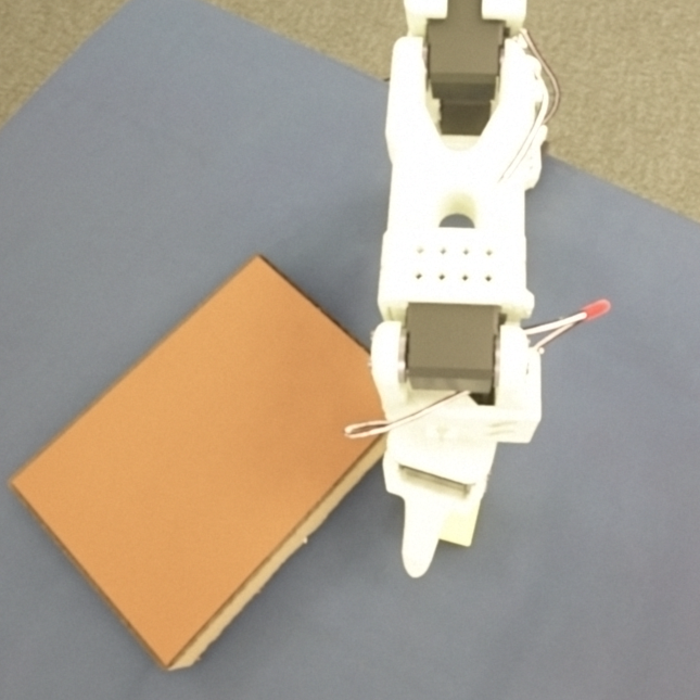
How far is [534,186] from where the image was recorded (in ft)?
1.565

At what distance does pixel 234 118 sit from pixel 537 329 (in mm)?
421

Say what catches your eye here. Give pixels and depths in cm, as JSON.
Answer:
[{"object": "brown cardboard box", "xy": [196, 504], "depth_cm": 40.6}]

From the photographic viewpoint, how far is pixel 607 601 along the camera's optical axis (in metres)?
0.377

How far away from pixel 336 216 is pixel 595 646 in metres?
0.367

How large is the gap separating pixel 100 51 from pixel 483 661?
2.011ft

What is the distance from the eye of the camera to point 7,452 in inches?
19.13

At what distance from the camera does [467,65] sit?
243 millimetres

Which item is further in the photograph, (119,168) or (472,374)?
(119,168)

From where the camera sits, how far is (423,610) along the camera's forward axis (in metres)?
0.398

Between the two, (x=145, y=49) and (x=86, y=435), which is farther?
(x=145, y=49)

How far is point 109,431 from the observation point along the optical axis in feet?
1.418

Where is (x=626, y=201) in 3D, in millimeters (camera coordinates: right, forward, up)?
(231, 458, 124)

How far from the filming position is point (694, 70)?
1.303 meters

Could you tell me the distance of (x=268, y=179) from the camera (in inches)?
20.55

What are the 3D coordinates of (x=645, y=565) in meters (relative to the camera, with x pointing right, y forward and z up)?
(0.200, 0.379, -0.143)

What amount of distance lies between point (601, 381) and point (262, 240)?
0.292 meters

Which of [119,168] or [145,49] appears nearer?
[119,168]
